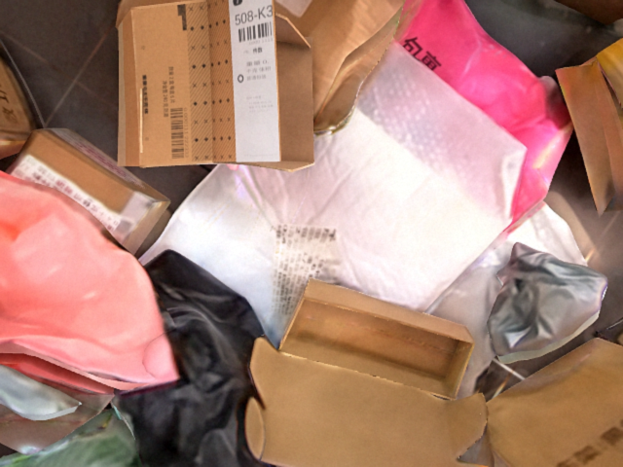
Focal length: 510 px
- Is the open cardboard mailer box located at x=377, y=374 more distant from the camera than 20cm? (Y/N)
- Y
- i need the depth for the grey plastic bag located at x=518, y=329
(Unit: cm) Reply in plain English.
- Maybe 53.7cm.
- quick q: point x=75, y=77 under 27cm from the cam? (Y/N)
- N
